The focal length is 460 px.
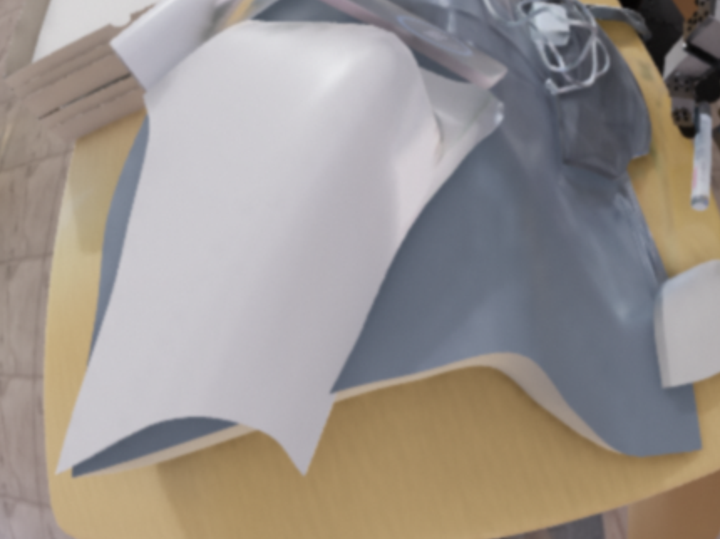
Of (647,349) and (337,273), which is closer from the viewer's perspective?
(337,273)

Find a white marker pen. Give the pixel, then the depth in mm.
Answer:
(704, 166), 320 mm

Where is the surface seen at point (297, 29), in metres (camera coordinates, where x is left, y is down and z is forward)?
(0.047, -0.160, 0.282)

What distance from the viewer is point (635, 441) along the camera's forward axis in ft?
1.036

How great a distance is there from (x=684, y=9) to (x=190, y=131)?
190.8 cm

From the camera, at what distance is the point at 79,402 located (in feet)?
0.923

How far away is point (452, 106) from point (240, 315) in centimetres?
20.5

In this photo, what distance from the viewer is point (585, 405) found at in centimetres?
30.0

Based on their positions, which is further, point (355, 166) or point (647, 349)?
point (647, 349)

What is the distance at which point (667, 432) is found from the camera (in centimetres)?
32.5

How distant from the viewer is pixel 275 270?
0.243 m

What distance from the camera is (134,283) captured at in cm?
27.9

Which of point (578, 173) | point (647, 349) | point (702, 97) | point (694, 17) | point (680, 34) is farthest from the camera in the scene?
point (680, 34)

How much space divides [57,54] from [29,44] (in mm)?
129

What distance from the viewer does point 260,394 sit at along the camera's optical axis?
9.82 inches

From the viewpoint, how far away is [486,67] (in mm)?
295

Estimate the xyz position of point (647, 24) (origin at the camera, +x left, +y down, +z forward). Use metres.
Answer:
(-0.746, -0.649, 0.935)

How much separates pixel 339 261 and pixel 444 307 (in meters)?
0.073
